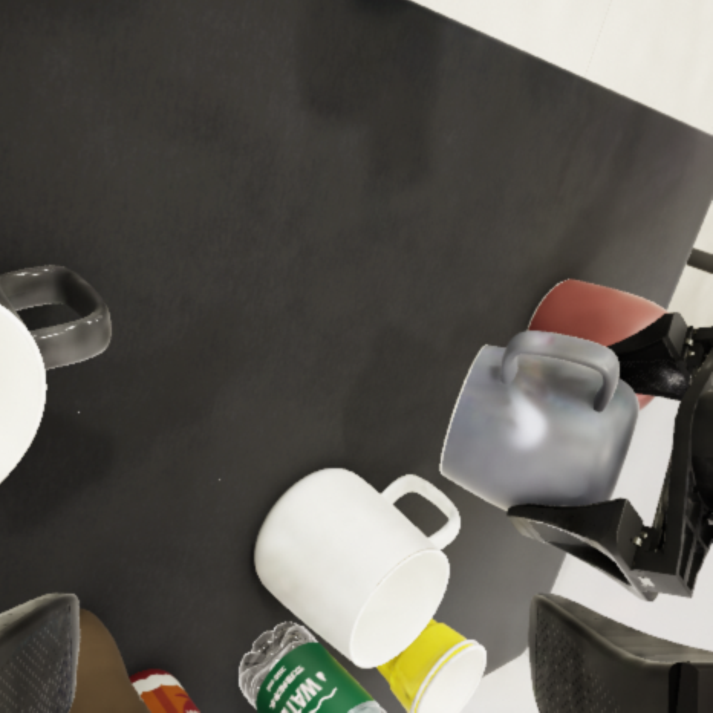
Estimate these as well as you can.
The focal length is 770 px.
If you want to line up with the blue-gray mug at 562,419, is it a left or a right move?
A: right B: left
A: right
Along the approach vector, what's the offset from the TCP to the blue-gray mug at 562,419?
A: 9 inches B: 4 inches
A: 9 inches
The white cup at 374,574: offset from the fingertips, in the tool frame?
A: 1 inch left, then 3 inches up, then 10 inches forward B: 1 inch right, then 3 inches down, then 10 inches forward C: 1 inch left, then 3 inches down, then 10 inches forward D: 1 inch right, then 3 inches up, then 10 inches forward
B: 1 inch right, then 3 inches down, then 10 inches forward
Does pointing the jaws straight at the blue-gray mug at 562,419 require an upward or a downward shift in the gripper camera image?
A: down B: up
B: up
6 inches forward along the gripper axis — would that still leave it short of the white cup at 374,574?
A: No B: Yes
B: Yes
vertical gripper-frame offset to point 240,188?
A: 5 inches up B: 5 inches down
A: 5 inches up
